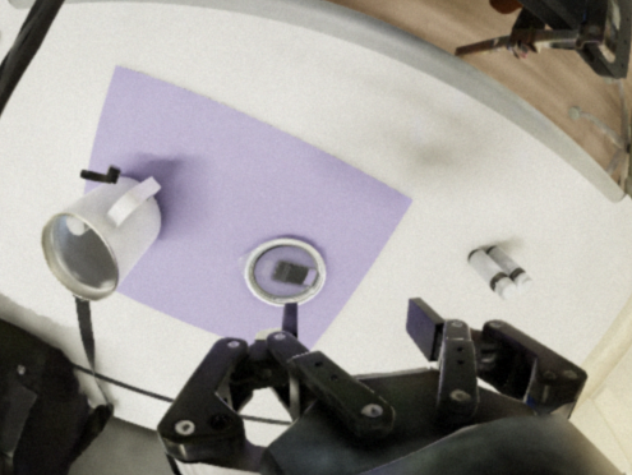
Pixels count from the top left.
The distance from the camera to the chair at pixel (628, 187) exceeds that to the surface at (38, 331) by 35.7 cm.
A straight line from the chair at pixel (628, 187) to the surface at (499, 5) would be 112.0 cm long.
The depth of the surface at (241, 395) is 10.8 cm.
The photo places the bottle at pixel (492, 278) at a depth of 28.5 cm.
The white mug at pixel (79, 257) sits 22.9 cm from the camera.
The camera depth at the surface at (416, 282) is 34.8 cm.
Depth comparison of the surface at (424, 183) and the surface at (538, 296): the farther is the surface at (538, 296).
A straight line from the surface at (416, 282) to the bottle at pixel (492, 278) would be 9.4 cm long.
